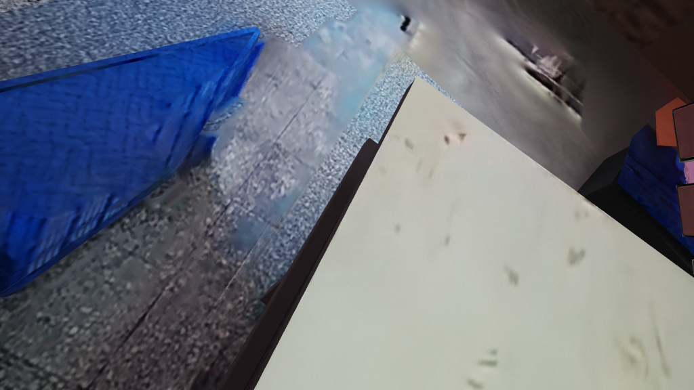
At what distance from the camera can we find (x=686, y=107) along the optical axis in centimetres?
16.7

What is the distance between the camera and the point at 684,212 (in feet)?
0.573

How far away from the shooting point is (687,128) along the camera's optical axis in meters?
0.168

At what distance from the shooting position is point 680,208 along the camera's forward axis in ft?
0.582

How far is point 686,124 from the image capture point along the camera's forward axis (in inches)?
6.62

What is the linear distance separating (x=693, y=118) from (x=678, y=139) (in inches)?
0.47

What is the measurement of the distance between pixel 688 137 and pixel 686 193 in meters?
0.026

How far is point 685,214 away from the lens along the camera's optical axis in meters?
0.174

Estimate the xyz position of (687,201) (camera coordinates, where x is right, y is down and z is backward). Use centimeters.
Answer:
(16.2, 0.3, -17.3)

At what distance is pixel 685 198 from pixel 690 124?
0.035m

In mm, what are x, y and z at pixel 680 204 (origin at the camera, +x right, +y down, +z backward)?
(162, 4, -177)

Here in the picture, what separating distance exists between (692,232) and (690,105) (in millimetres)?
59

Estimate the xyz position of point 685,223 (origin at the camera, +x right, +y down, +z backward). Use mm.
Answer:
(163, 14, -175)

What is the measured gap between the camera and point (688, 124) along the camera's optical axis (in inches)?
6.58

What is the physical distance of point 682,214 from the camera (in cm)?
17.6

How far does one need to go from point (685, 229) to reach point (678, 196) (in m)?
0.016

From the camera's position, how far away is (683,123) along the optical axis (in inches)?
6.68

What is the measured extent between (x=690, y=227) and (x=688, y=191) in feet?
0.056
